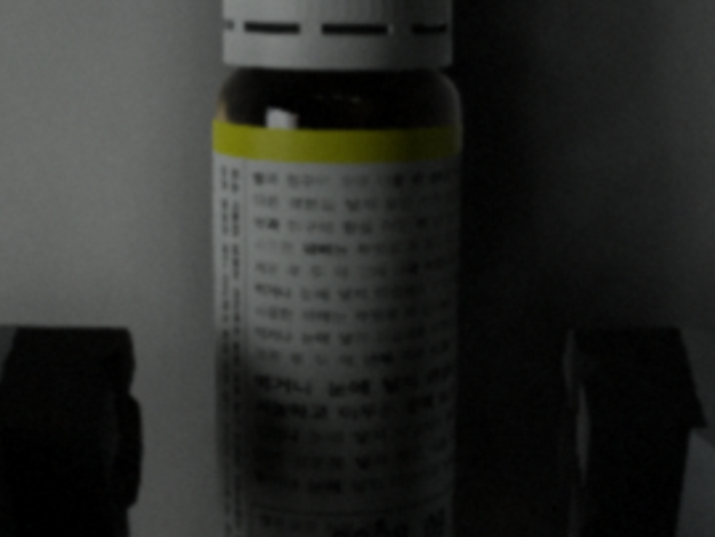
<question>Where along the depth axis is the white bottle at (x=304, y=522), counting from the camera? Report lengths in centimeters.</question>
<answer>14.3 cm</answer>
<question>Between point (x=344, y=1) and point (x=623, y=163), what's closest to the camera?</question>
<answer>Point (x=344, y=1)</answer>
<question>If I'm looking through this camera, how far away is point (x=368, y=136)? Report lengths in centimeters.</question>
<answer>13.6 cm</answer>
